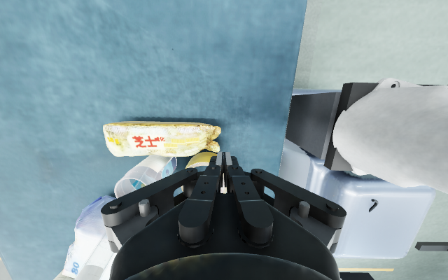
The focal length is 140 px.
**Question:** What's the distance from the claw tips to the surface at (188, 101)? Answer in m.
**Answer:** 0.168m.

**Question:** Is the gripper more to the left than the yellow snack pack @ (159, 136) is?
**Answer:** No.

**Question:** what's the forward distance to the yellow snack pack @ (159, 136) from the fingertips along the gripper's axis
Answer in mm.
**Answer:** 87mm.

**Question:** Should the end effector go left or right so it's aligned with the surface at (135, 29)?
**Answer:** Left.

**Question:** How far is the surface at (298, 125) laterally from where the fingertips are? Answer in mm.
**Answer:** Right by 215mm.

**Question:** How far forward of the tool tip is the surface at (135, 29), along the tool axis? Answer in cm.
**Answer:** 14.1cm.

